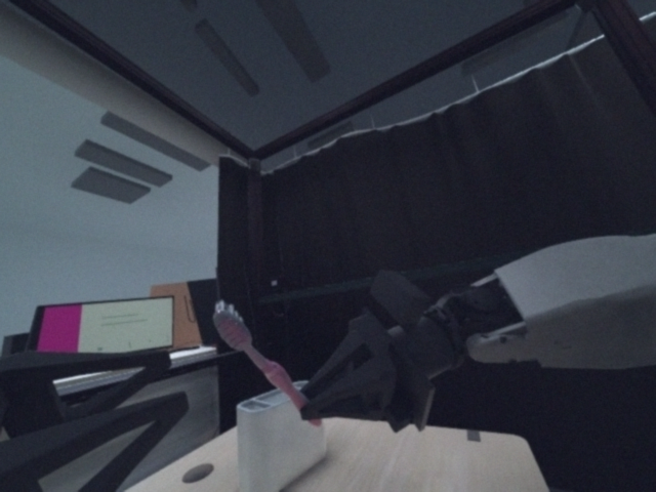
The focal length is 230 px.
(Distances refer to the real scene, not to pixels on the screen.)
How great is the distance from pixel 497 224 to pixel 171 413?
156.3cm

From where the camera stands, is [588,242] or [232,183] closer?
[588,242]

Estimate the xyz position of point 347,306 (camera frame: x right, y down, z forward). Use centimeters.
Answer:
(12.8, 39.1, 149.5)

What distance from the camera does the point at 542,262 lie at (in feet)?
0.811

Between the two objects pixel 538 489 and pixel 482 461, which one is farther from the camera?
pixel 482 461

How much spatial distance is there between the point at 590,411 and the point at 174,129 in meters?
2.723

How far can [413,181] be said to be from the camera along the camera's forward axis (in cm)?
155.5

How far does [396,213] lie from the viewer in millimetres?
1491

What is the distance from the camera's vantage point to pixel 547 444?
1.058 meters

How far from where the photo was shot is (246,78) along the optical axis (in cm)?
141.1

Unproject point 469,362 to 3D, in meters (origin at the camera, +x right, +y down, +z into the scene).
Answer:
(0.755, 0.619, 1.240)

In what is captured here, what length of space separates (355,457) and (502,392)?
3.852 ft

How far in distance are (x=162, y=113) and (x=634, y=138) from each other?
2.632 m

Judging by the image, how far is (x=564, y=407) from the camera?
1062 mm

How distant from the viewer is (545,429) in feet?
3.506

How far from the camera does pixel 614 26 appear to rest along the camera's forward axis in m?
0.896

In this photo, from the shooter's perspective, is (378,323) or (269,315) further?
(269,315)
